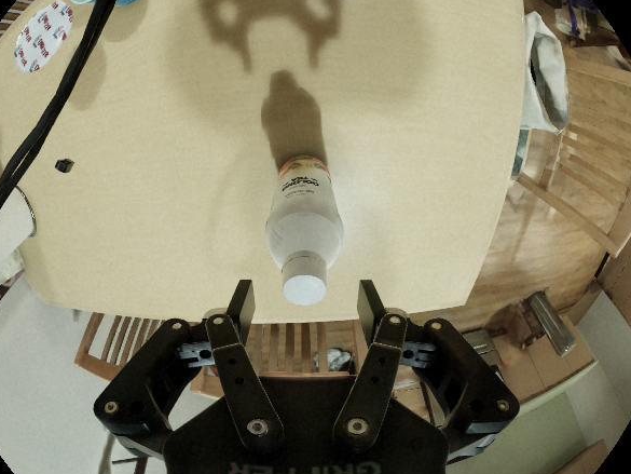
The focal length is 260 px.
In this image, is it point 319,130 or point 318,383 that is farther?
point 319,130

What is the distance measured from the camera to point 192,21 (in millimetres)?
210

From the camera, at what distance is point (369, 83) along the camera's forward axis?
271mm

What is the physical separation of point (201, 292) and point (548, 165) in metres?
1.04

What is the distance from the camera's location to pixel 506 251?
143.3cm

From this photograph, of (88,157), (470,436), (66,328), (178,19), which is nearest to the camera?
(470,436)

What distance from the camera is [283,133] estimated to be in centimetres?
30.4

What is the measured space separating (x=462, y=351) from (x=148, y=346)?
123 millimetres

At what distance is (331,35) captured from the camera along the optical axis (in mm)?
236

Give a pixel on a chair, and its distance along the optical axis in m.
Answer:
[100,368], 0.563 m

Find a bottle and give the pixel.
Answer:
(290, 224)

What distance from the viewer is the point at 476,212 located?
0.38 metres

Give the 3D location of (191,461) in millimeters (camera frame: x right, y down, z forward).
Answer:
(-32, 59, 43)

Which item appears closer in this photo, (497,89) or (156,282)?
(497,89)

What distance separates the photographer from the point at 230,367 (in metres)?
0.07

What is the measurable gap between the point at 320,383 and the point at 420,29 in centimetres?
36.4

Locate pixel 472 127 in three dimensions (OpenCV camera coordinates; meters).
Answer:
(0.227, -0.155, 0.299)

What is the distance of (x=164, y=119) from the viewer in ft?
0.91

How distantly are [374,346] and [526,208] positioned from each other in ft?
5.85
